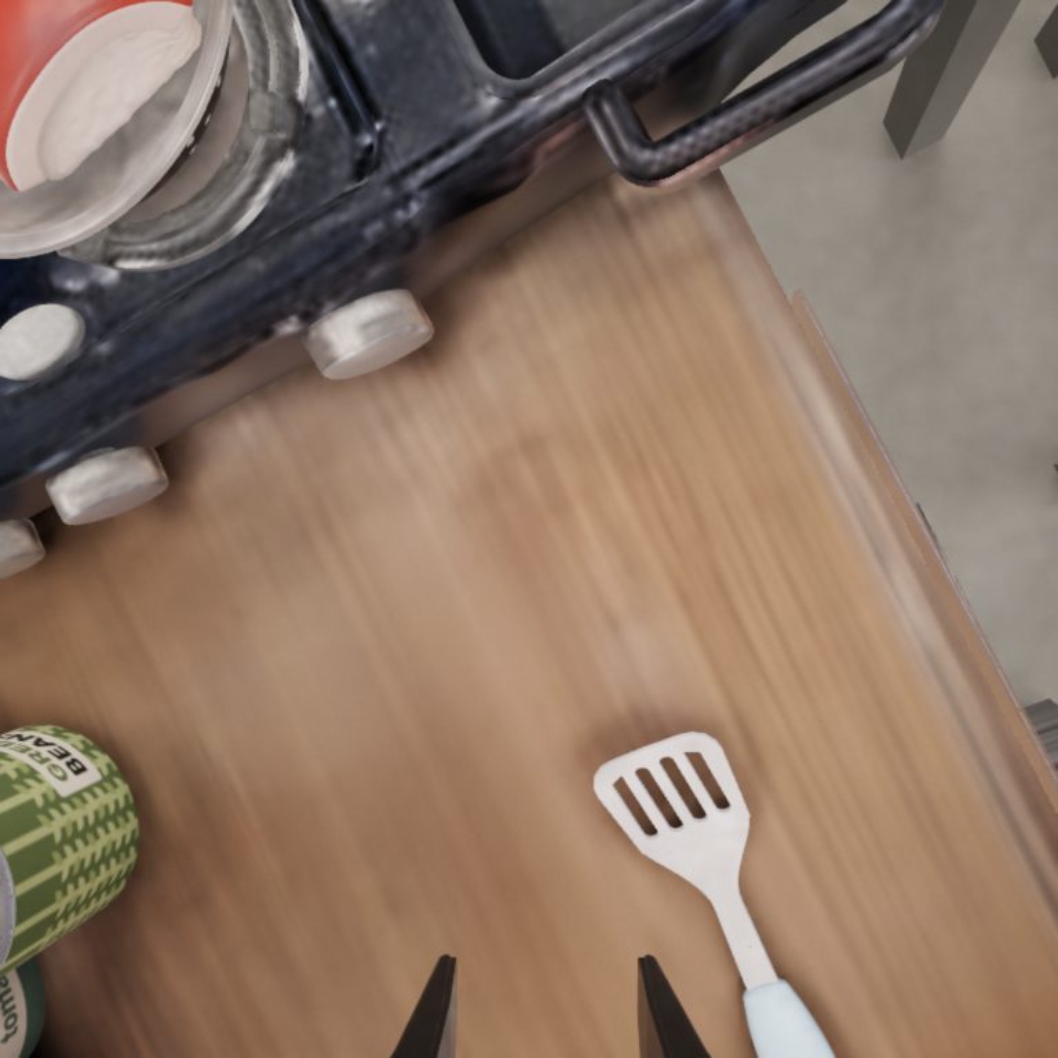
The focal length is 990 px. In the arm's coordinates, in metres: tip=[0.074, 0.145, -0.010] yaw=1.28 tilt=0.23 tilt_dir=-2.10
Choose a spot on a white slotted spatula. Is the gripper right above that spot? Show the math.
White slotted spatula: at (772, 1024)
Spot straight below the gripper: (615, 817)
Offset right in the image ≈ 0.041 m
Offset up in the image ≈ -0.053 m
Image right, in the arm's axes = (cos(yaw), sin(yaw)) = (cos(1.28), sin(1.28)) = (0.287, 0.958)
Image up, in the arm's axes = (-sin(yaw), cos(yaw)) = (-0.958, 0.287)
Move = offset right * image right + offset up * image up = 0.041 * (0.287, 0.958) + (-0.053) * (-0.958, 0.287) = (0.063, 0.024) m
Target = tip + move = (0.074, 0.145) + (0.063, 0.024) = (0.137, 0.169) m
Distance to move = sqrt(0.063^2 + 0.024^2) = 0.067 m
Lined up (within 0.02 m)? 0.067 >= 0.02, so no
